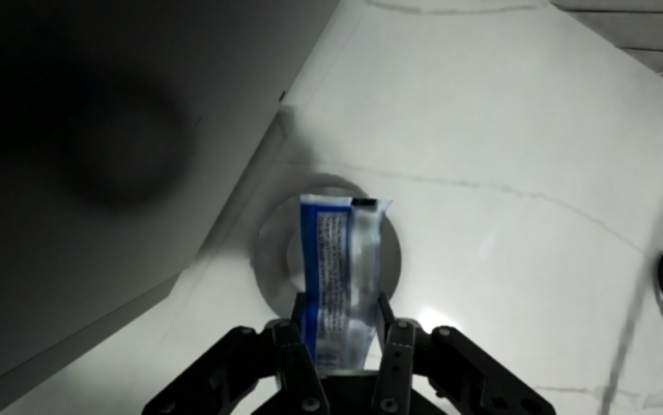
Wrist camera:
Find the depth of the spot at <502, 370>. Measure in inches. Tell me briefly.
Somewhere near 5.2 inches.

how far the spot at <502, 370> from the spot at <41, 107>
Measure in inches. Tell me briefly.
Roughly 6.7 inches in a straight line.

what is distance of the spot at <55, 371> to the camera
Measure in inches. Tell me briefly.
Close to 7.0 inches.

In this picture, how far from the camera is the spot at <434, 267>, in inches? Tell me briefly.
Close to 13.5 inches.

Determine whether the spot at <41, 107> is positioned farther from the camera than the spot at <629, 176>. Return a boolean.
False

